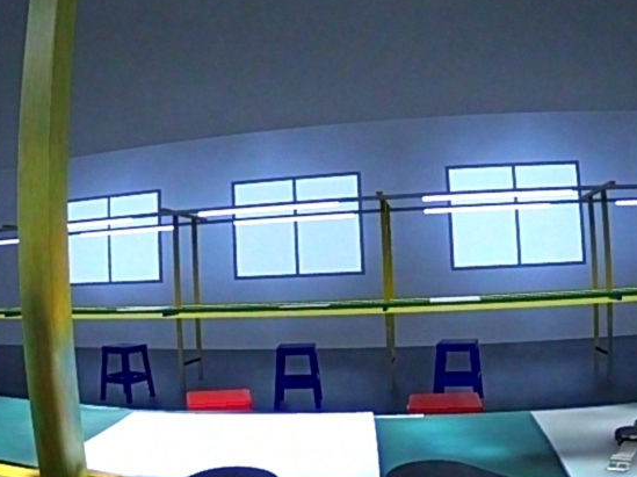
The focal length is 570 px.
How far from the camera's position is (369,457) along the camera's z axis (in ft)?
1.972

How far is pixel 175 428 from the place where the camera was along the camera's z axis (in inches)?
29.53

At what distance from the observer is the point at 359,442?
66.4 cm

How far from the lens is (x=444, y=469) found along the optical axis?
0.113 metres

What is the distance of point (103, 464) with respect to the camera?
57.9 cm

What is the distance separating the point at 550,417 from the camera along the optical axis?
0.704m

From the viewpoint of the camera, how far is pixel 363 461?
590mm

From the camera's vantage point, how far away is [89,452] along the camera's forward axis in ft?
2.052
